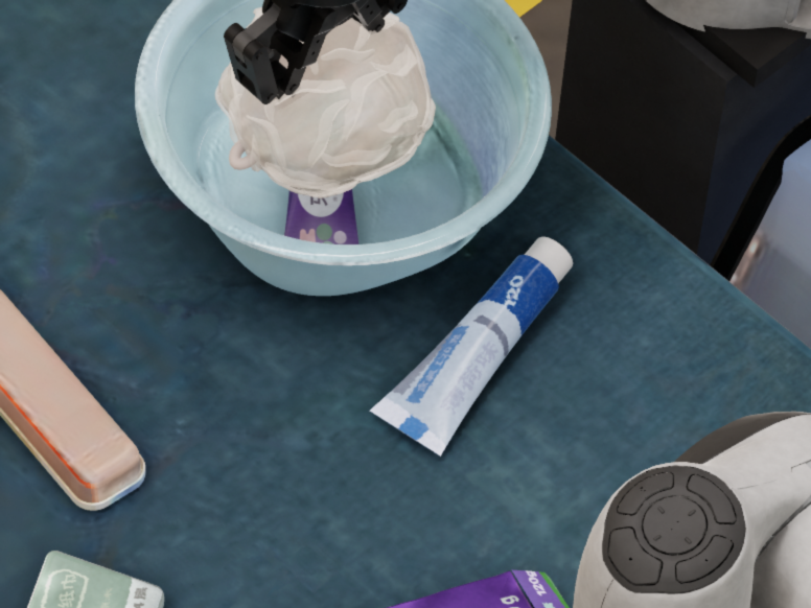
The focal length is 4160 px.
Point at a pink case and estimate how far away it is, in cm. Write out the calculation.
Location: (72, 410)
Opposite edges: (18, 428), (77, 377)
Size in pixels = sqrt((77 - 18)^2 + (428 - 377)^2) = 78 px
Physical size ≈ 4.7 cm
Distance = focal length * physical size / size in pixels = 4160 * 4.7 / 78 = 250.7 cm
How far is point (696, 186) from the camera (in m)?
2.836
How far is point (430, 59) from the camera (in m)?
2.687
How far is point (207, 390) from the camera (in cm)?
256.3
